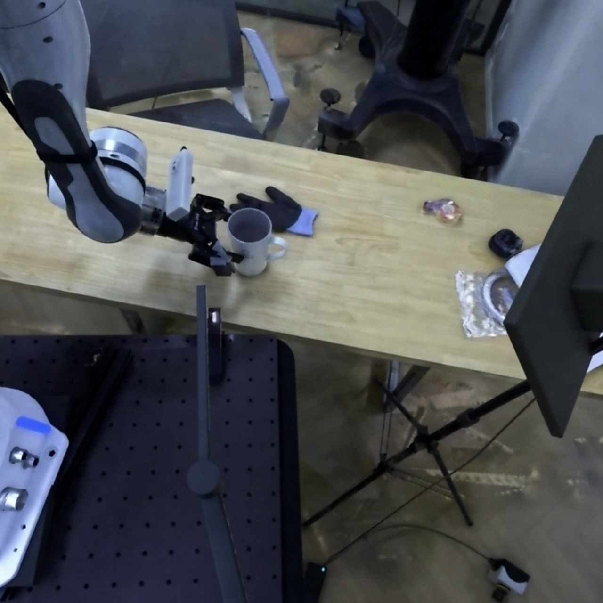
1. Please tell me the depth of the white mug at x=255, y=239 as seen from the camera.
It's about 0.99 m away.
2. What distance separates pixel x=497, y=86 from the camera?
It's about 2.30 m away.
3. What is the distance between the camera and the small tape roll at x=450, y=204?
The small tape roll at x=450, y=204 sits about 1.11 m away.
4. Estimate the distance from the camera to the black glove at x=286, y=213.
It's roughly 1.06 m from the lens.
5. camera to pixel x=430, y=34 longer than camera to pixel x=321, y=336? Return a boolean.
True
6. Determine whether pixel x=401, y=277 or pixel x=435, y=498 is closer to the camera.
The nearer one is pixel x=401, y=277.
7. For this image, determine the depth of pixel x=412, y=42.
The depth is 1.94 m.
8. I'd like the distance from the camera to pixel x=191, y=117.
Maybe 1.53 m.
